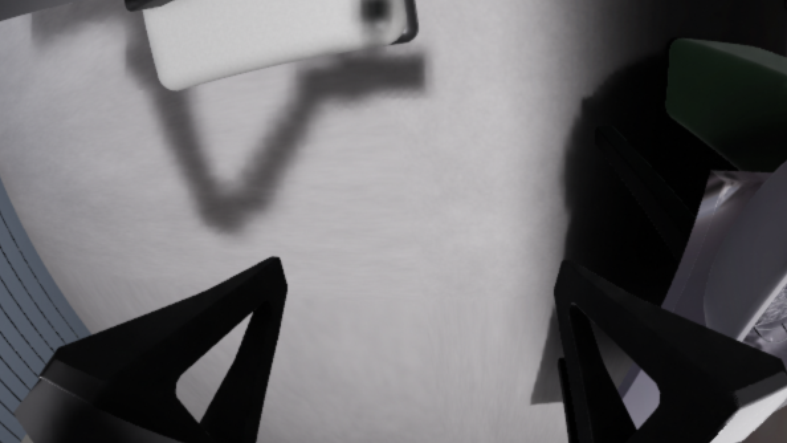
Before approaching the surface at (x=766, y=275), how far must I move horizontally and vertically to be lined up?
Answer:
right 11.8 inches, down 3.5 inches
how far left or right do the fingers have to go to be in line with the surface at (x=771, y=212)
Answer:
right 13.0 inches
Given the gripper's current pointing direction, how far ahead of the fingertips is the surface at (x=771, y=212)?
Answer:
4.7 inches
How far forward, along the gripper's axis, is the surface at (x=766, y=275) from the tips of the jaws?
Answer:
2.9 inches
